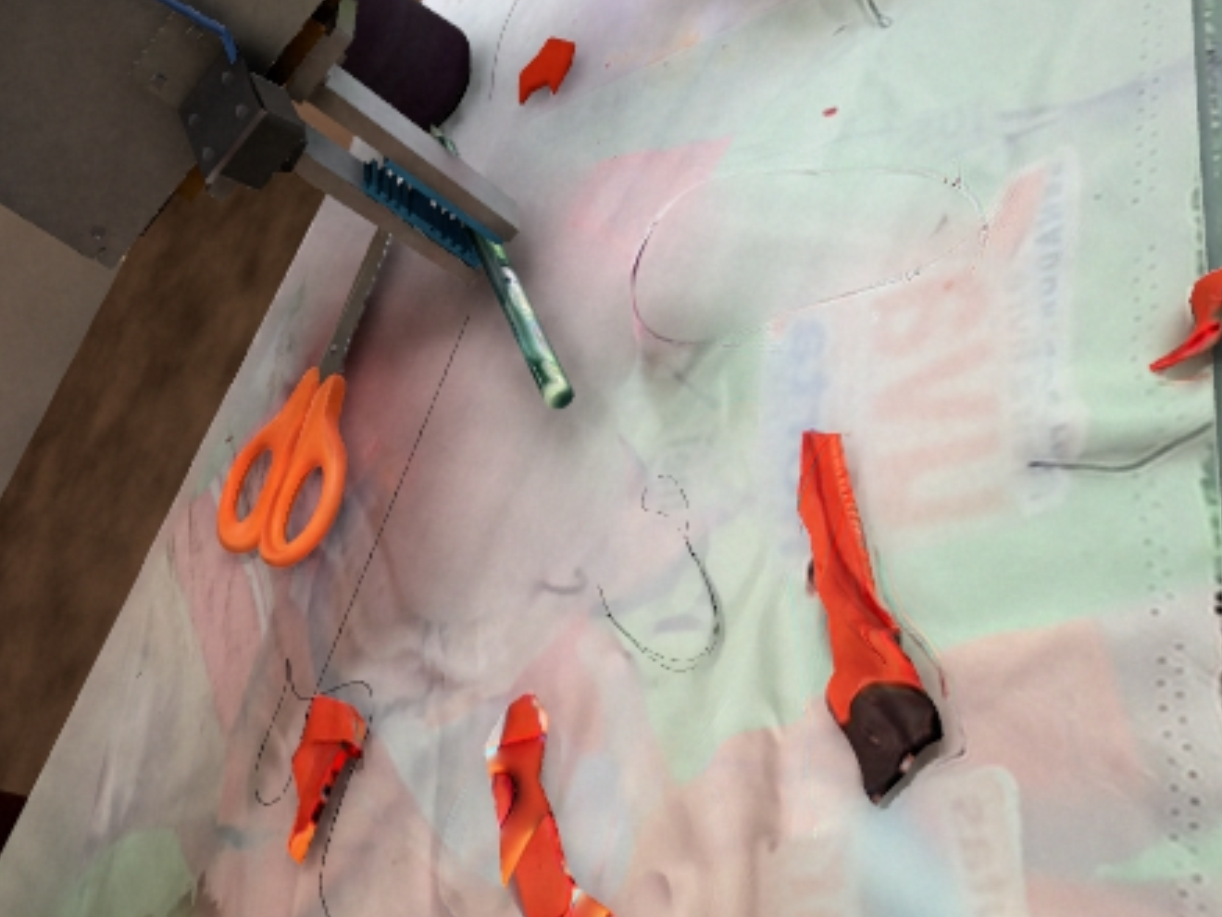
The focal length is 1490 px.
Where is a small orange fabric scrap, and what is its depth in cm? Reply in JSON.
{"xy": [315, 773], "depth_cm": 44.2}
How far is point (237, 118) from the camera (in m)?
0.407
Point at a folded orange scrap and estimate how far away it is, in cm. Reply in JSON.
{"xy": [542, 912], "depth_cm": 37.0}
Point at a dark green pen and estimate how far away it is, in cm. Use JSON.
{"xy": [545, 357], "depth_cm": 43.5}
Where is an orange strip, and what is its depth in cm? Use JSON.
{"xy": [865, 707], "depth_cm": 33.1}
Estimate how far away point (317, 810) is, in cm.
43.7
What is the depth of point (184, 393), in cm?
220.7
